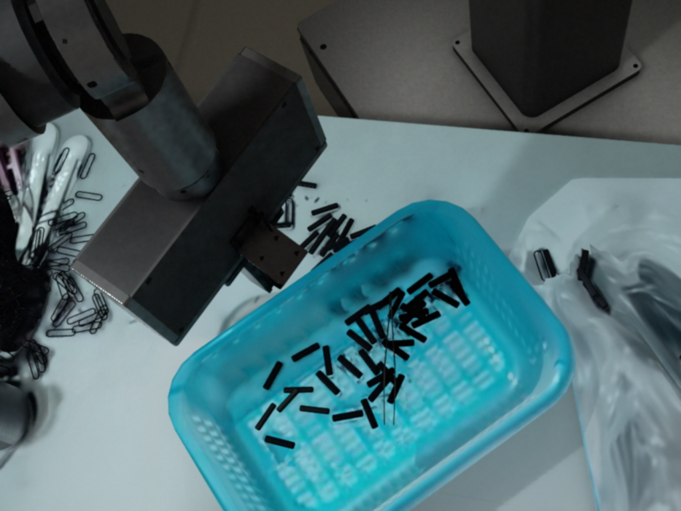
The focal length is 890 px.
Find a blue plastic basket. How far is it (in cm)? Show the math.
Location: (481, 382)
Opposite edges: (212, 493), (523, 276)
Span in pixels = √((523 − 212)² + (493 − 276)²) = 379 px
Actual span ≈ 29.4 cm
Depth = focal length × actual span ÷ span in pixels = 890 × 29.4 ÷ 379 = 69.0 cm
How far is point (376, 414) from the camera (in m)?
0.744
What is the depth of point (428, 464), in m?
0.720
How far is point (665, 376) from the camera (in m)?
0.635
